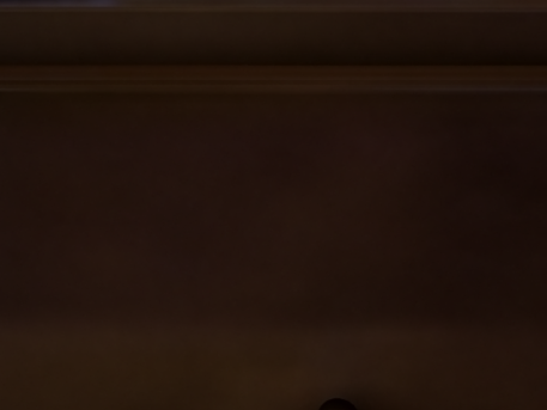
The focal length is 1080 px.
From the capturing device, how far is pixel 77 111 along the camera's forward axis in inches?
6.88

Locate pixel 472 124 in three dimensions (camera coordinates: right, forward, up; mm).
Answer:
(32, 171, 13)

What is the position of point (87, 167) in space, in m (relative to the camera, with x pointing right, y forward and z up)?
(-0.030, 0.178, 0.006)

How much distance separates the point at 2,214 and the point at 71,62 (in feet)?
0.097

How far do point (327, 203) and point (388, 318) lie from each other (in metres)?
0.023

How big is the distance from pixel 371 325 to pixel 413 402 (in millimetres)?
16

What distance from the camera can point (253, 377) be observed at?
0.616ft

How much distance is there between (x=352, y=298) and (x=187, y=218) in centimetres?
3.1

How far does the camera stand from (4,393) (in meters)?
0.192

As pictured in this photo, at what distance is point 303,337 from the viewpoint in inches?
7.28

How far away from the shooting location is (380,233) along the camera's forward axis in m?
0.178

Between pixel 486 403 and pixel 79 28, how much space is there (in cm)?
9.6

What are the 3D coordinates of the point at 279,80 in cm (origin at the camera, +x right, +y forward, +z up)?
(0.1, 17.3, 2.0)

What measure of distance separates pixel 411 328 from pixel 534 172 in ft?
0.111

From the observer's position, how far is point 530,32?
0.184 m

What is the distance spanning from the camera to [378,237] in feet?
0.585

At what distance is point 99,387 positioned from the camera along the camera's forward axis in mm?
190

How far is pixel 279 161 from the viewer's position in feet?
0.575
